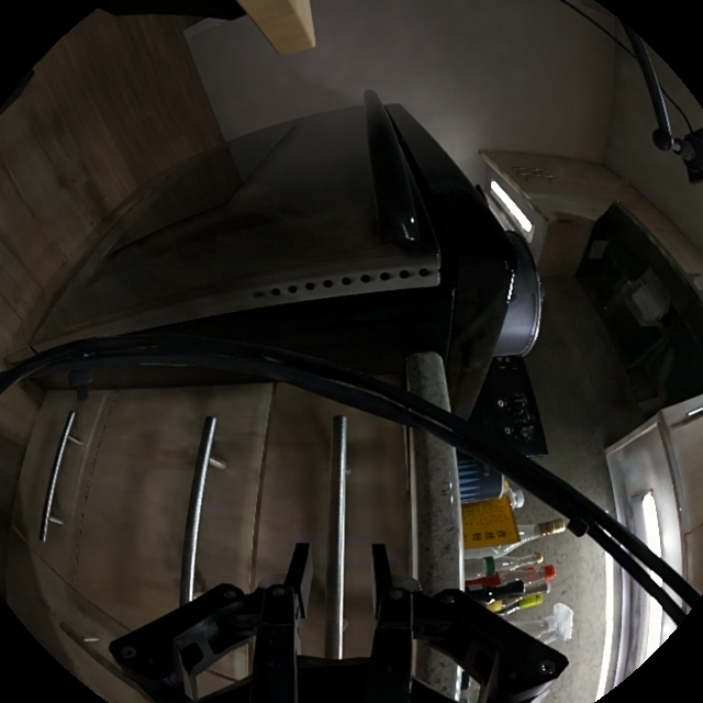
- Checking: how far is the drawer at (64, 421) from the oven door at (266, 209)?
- Looks like 502 mm.
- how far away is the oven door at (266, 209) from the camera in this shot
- About 251 mm from the camera.
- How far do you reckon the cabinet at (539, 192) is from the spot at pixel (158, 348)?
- Best guess: 1395 mm.
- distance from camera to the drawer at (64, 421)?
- I'd say 330 mm.
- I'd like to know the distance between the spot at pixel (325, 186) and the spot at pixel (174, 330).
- approx 198 mm
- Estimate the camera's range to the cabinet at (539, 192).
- Roughly 951 mm from the viewpoint.
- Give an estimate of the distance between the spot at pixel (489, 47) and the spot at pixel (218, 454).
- I'd say 1927 mm.
